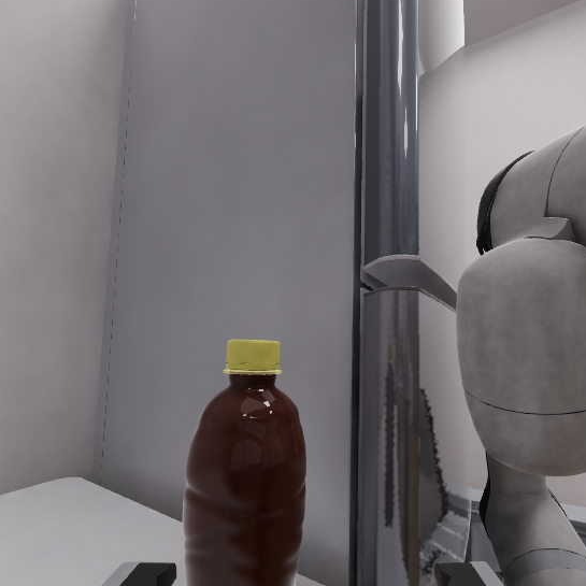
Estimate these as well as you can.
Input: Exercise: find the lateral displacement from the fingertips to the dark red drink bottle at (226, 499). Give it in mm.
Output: 39 millimetres left
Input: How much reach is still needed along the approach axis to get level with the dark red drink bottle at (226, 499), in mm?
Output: approx. 44 millimetres
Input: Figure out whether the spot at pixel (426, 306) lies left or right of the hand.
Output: right
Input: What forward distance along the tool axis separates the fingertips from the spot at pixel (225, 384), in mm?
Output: approx. 305 millimetres
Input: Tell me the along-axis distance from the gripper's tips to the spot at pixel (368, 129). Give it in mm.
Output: approx. 210 millimetres
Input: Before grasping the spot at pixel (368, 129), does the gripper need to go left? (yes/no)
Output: no
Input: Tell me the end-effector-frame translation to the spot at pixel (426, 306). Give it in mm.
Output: 104 millimetres right; 110 millimetres up; 195 millimetres forward
